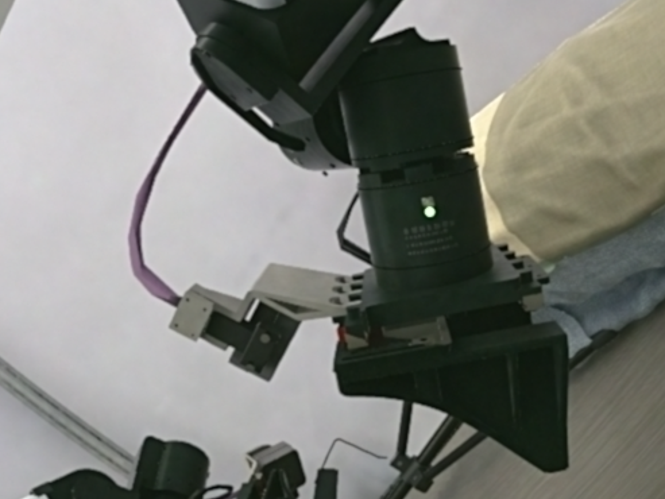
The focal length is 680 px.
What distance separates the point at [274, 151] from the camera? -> Approximately 93.4cm.
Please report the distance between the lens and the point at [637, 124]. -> That's 46.1cm.
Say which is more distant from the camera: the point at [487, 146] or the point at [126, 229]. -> I'd go with the point at [126, 229].
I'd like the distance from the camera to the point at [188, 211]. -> The point at [188, 211] sits about 98.0cm away.
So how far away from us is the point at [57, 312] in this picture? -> Approximately 107.0cm.
